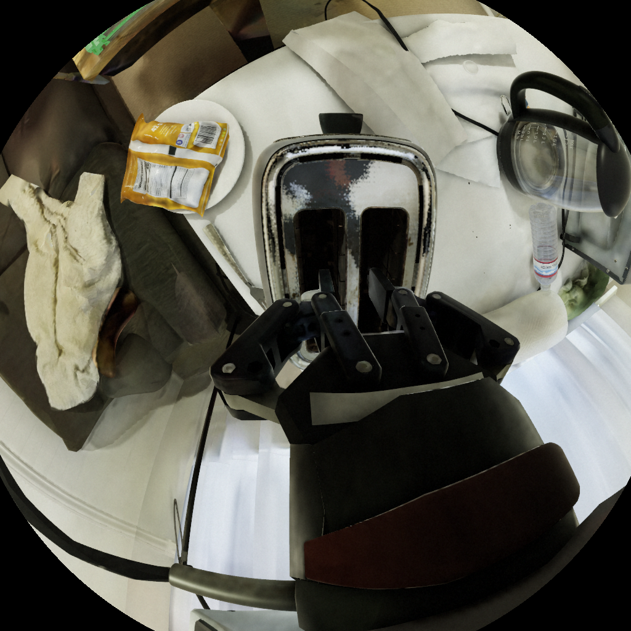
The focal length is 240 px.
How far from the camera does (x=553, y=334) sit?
0.328 meters

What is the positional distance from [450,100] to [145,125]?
1.422ft

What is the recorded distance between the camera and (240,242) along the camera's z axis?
0.352 meters

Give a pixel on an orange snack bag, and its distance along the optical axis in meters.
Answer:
[179, 179], 0.254 meters

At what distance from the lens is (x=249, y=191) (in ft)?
1.013

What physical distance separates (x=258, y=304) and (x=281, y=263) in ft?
0.798

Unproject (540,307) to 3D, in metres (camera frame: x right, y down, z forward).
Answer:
(0.463, -0.016, 0.350)

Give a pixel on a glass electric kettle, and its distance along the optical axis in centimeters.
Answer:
(540, 169), 18.4 centimeters

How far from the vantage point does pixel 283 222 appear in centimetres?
16.6

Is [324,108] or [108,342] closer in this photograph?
[324,108]

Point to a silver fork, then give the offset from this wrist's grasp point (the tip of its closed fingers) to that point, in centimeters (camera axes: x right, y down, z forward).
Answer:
[258,296], offset (-12.0, -0.8, 23.4)

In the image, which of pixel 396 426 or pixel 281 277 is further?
pixel 281 277

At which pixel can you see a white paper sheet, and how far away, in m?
(411, 92), 0.207 m

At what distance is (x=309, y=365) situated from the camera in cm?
9.0

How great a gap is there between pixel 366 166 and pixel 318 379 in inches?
5.66

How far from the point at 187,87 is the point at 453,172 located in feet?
3.768

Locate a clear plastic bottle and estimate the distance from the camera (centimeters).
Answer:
(548, 231), 27.9 centimeters

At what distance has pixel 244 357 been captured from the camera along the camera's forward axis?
87 mm

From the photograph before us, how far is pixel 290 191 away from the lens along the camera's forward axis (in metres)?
0.153

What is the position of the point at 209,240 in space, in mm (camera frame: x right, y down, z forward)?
(-167, -118, 345)

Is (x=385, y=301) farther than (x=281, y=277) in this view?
No

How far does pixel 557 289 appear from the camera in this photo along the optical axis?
41.6 centimetres
